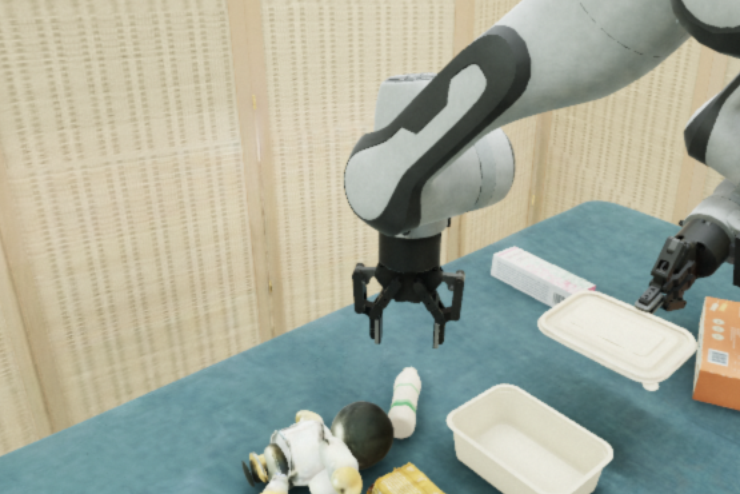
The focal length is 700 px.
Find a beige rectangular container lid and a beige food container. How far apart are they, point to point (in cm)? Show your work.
Beige rectangular container lid: at (595, 334), depth ~ 90.1 cm
Beige food container: at (518, 450), depth ~ 88.7 cm
Gap across the image ~ 17.5 cm
Depth gap = 90.1 - 88.7 = 1.4 cm
Straight-line distance = sqrt(gap across the image**2 + depth gap**2) = sqrt(17.5**2 + 1.4**2) = 17.6 cm
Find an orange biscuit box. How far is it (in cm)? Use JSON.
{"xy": [731, 365], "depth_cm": 99.2}
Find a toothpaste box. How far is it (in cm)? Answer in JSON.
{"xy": [511, 265], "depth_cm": 126.6}
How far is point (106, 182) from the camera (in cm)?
139.8
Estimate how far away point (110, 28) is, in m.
1.299
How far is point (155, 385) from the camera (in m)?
1.629
